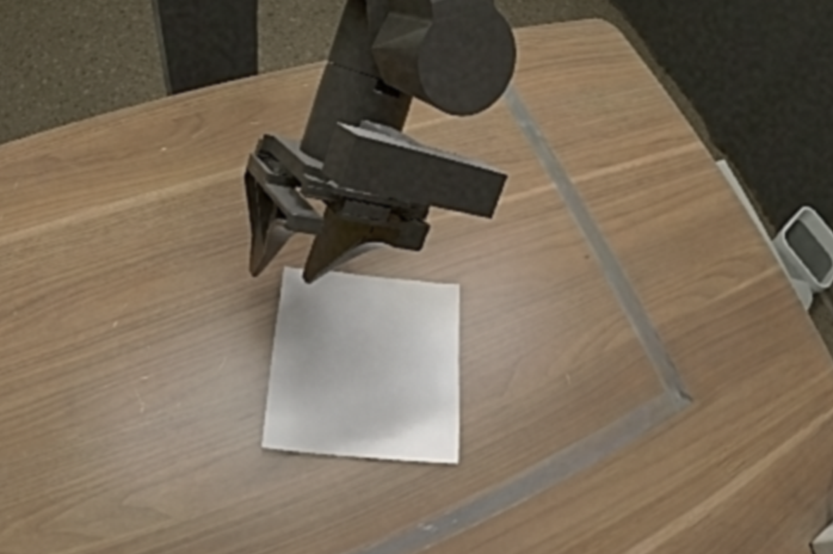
Prompt: Any idea how wide the white square sheet is, in meters?
Response: 0.152m

